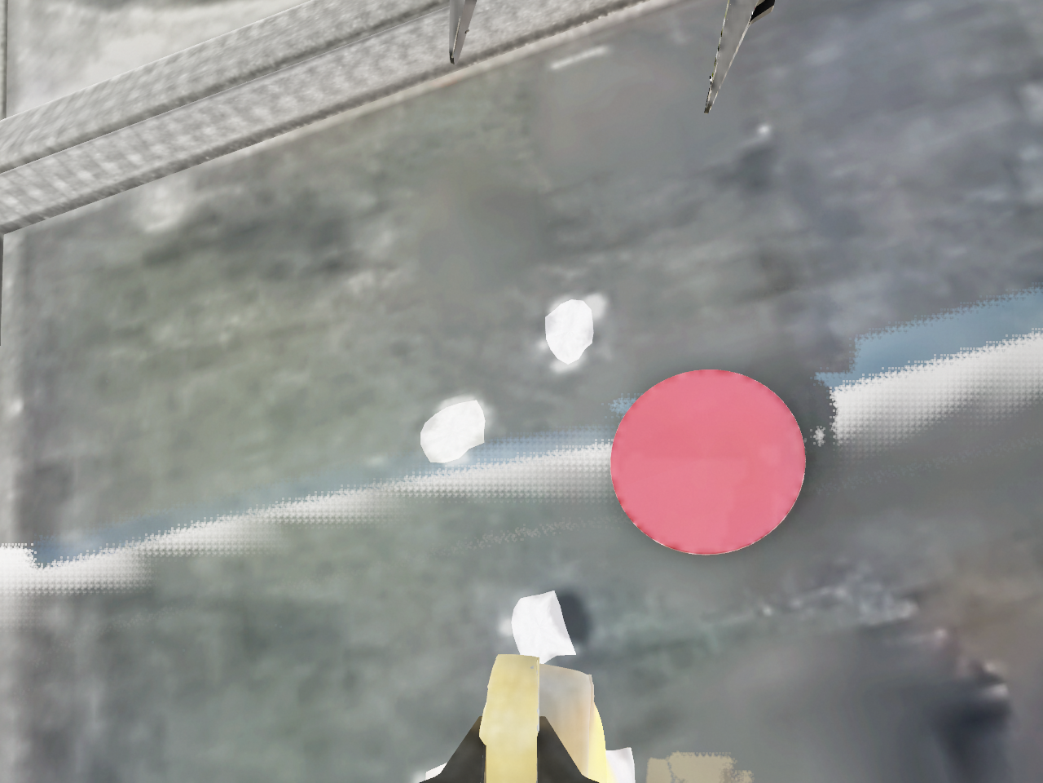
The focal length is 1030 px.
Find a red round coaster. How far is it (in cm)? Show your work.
Position in the image: (668, 452)
Endpoints: (610, 462), (804, 462)
Apparent size = 804 - 610 = 194 px
Actual size ≈ 9.0 cm
Depth = focal length * actual size / apparent size = 1030 * 9.0 / 194 = 47.8 cm
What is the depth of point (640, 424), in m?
0.499
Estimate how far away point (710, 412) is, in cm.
49.2
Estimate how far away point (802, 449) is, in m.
0.473
